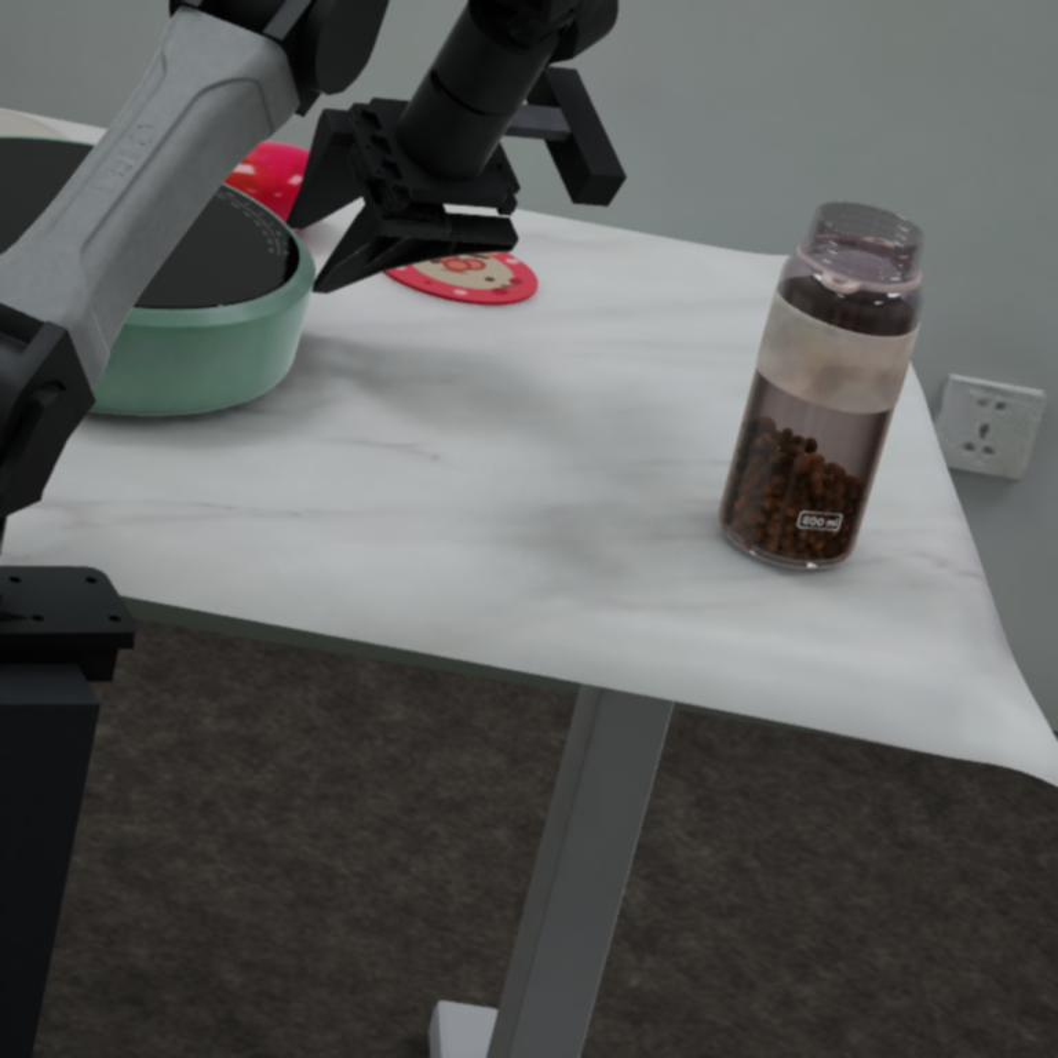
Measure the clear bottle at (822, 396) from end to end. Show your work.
Real size ≈ 20.8 cm
Edge pixels: (776, 563), (875, 206)
Apparent size = √((875 - 776)² + (563 - 206)²) = 370 px
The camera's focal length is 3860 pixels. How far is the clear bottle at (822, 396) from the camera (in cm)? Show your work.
Distance from the camera = focal length × real size / apparent size = 3860 × 20.8 / 370 = 217.0 cm
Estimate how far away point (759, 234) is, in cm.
343.8
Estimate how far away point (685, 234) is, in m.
3.434
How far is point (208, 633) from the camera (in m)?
3.562
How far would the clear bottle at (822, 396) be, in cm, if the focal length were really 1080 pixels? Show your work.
Distance from the camera = focal length × real size / apparent size = 1080 × 20.8 / 370 = 60.7 cm
